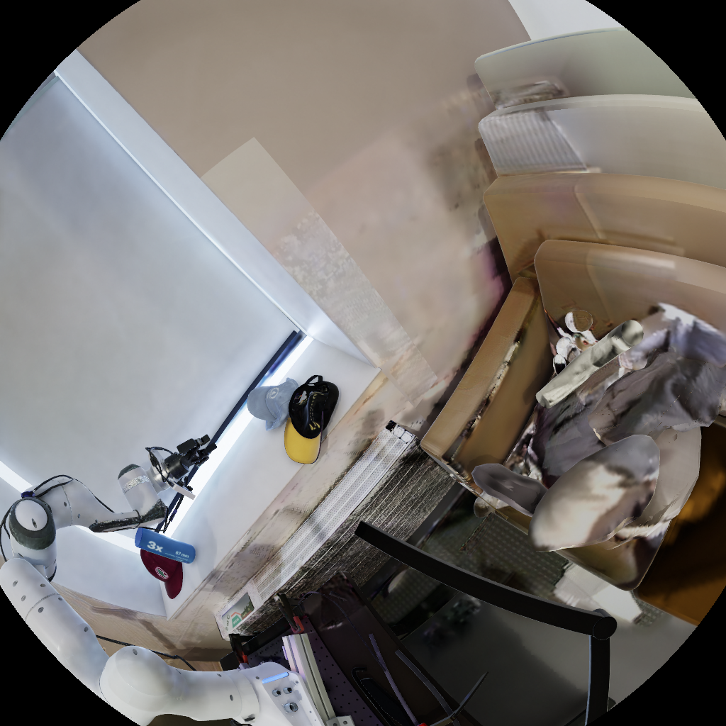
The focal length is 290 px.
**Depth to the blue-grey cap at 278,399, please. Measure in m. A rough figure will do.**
About 0.91 m.

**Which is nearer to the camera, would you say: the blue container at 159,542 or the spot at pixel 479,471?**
The spot at pixel 479,471.

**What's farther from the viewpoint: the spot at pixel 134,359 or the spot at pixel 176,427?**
The spot at pixel 176,427.

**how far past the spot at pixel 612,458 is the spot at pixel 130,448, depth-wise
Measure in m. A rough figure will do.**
About 0.38 m.

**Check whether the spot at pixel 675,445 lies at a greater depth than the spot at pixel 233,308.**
No.

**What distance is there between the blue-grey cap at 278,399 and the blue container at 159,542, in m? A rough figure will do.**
About 0.66 m.

